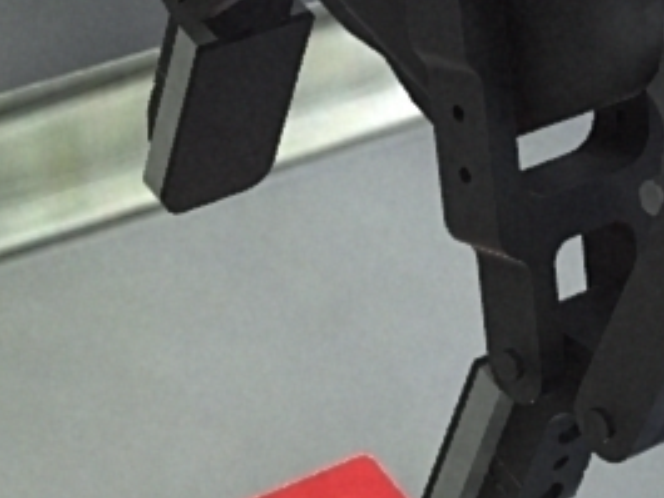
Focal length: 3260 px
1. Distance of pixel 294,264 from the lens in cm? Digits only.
65.7
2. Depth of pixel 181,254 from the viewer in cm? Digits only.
65.2
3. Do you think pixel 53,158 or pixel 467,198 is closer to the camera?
pixel 467,198
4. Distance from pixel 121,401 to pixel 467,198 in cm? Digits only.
18.5
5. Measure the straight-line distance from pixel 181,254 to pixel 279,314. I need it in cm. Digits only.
2.4
